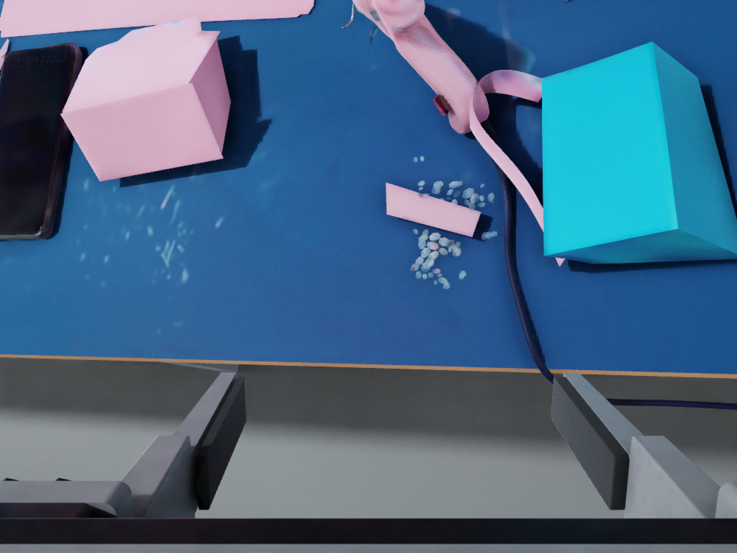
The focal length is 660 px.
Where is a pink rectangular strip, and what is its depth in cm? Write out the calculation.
Location: (432, 216)
Edge pixels: (386, 198), (475, 226)
Apparent size = sqrt((475 - 386)^2 + (226 - 198)^2) = 93 px
Physical size: about 6.0 cm
Distance = focal length * physical size / apparent size = 660 * 6.0 / 93 = 42.6 cm
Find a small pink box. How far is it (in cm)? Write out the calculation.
Location: (177, 77)
Edge pixels: (61, 115), (226, 84)
Apparent size = sqrt((226 - 61)^2 + (115 - 84)^2) = 168 px
Physical size: about 11.5 cm
Distance = focal length * physical size / apparent size = 660 * 11.5 / 168 = 45.2 cm
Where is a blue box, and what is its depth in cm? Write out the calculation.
Location: (610, 189)
Edge pixels: (583, 65), (620, 263)
Apparent size = sqrt((620 - 583)^2 + (263 - 65)^2) = 201 px
Physical size: about 11.1 cm
Distance = focal length * physical size / apparent size = 660 * 11.1 / 201 = 36.4 cm
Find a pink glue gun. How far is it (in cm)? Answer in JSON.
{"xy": [455, 104], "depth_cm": 39.1}
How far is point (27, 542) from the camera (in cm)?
7.8
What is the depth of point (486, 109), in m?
0.393
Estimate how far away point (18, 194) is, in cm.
51.0
